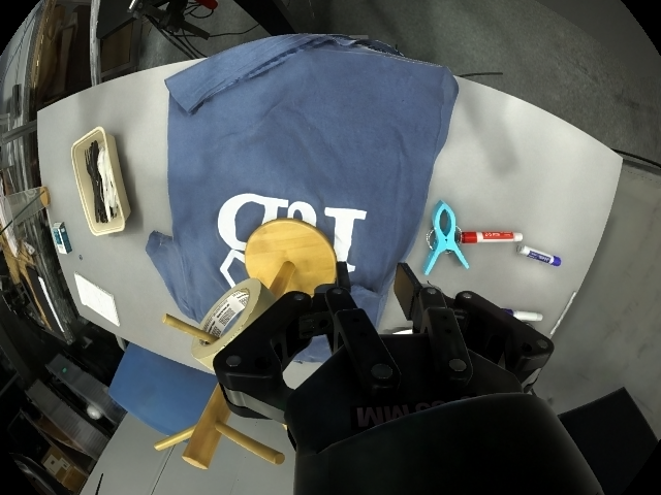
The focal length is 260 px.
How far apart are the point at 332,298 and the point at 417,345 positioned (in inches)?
1.75

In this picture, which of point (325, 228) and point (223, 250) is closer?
point (325, 228)

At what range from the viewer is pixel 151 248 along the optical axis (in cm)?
46.0

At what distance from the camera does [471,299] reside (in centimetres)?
11.7

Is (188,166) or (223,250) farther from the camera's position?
(223,250)

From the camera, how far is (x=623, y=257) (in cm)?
57.0

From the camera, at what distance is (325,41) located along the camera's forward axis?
0.309 metres

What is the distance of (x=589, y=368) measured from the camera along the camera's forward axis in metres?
0.634

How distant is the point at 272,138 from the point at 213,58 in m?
0.173

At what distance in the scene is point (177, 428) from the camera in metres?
0.692

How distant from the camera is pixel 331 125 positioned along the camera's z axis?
351 mm

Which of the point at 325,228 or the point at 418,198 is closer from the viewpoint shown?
the point at 418,198

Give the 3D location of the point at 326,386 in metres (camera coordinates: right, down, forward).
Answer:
(-0.001, 0.043, 0.073)

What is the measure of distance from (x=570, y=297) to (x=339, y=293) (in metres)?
0.629

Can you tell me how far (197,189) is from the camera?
41.2cm

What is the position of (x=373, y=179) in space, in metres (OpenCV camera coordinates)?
(0.064, -0.100, 0.378)

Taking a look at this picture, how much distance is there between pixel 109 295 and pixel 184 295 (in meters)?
0.327

